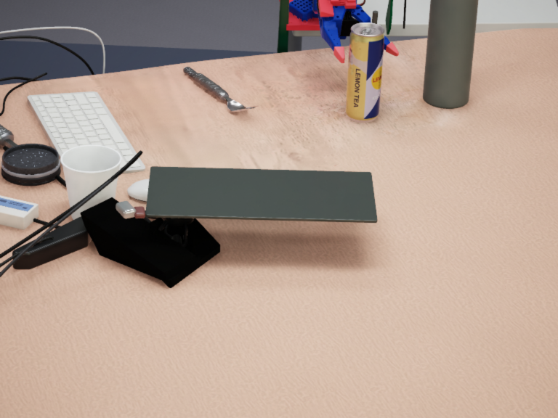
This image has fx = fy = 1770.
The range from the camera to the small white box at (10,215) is two hundred thirty-eight centimetres.
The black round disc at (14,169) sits two hundred forty-eight centimetres from the camera.
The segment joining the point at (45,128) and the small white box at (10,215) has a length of twenty-nine centimetres.
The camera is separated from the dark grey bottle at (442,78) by two hundred seventy-four centimetres.
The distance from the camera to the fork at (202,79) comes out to two hundred eighty centimetres.
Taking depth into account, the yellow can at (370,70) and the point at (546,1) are sixty-one centimetres apart.
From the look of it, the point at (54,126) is two hundred sixty-four centimetres from the camera.
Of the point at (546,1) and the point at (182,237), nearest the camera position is the point at (182,237).
